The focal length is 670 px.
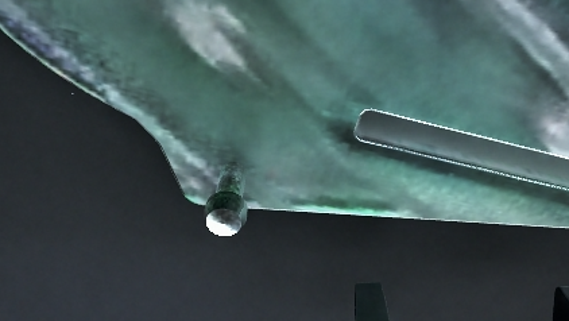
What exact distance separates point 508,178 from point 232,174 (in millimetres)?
78

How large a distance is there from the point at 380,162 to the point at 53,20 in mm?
92

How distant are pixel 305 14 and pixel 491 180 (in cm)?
7.2

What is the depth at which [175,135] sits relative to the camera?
0.601 feet

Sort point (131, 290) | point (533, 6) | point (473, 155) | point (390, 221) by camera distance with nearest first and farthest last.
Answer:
point (533, 6)
point (473, 155)
point (390, 221)
point (131, 290)

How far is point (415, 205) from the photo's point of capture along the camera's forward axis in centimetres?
19.3

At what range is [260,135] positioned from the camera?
18.2cm

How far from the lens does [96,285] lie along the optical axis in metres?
0.245

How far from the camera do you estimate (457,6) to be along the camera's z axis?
0.158 metres

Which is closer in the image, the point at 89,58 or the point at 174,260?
the point at 89,58

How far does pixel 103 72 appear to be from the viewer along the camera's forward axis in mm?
173

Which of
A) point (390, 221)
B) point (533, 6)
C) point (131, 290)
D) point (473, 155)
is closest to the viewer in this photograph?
point (533, 6)

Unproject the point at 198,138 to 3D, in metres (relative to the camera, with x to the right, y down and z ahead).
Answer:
(-0.023, -0.006, 0.183)

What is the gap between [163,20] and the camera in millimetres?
165

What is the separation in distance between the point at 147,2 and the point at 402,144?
77 mm

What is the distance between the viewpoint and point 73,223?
0.752 feet

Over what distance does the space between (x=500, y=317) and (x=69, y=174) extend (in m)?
0.162

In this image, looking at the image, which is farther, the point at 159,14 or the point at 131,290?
the point at 131,290

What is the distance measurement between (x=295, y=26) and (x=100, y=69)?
51mm

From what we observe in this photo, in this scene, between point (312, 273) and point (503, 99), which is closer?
point (503, 99)

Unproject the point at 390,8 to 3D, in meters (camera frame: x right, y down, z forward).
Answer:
(0.026, -0.037, 0.160)

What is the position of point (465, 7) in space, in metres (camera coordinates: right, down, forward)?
(0.044, -0.037, 0.158)

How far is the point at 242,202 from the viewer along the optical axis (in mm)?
172
